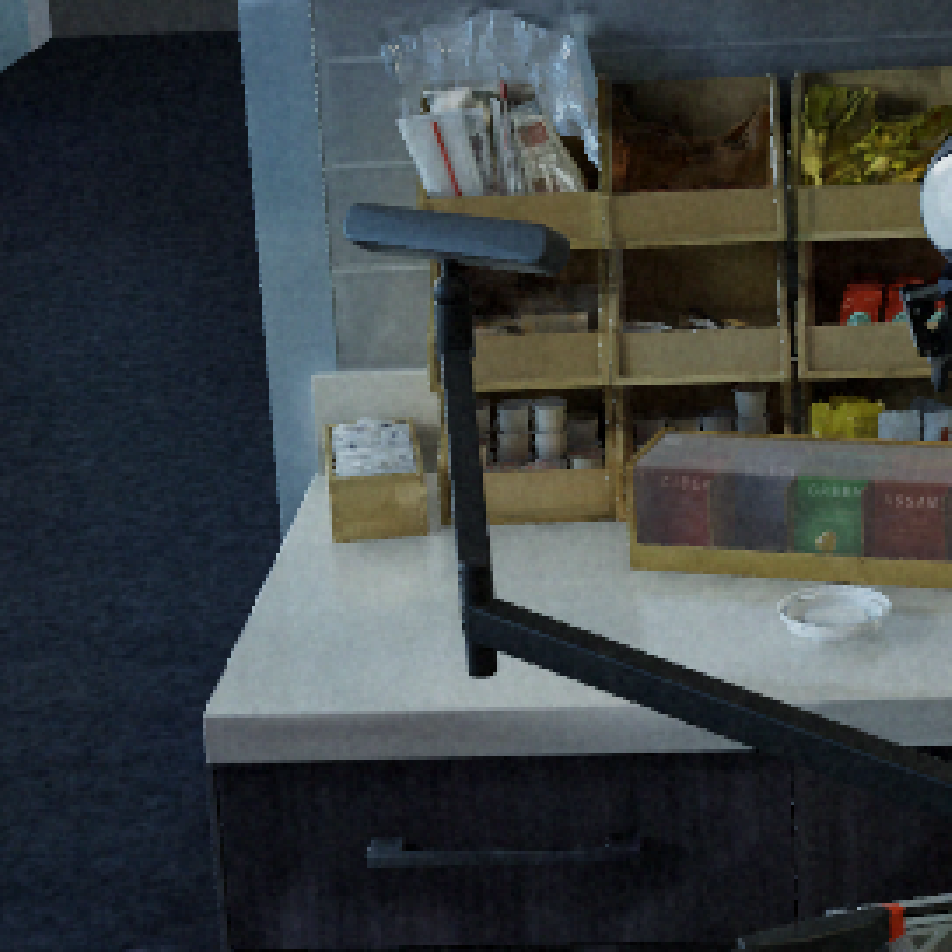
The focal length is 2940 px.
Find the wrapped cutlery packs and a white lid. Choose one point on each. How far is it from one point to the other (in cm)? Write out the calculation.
Wrapped cutlery packs: pixel (481, 152), depth: about 264.4 cm
White lid: pixel (820, 621), depth: about 244.2 cm
Difference in the image plane: about 49.5 cm
Depth difference = 264.4 - 244.2 = 20.2 cm
Distance = sqrt(difference in the image plane^2 + depth difference^2) = sqrt(49.5^2 + 20.2^2) = 53.5 cm
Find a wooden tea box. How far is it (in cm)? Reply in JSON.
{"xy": [768, 484], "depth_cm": 252.6}
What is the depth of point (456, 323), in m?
2.089
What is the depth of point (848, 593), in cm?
246.8
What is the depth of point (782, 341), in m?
2.662
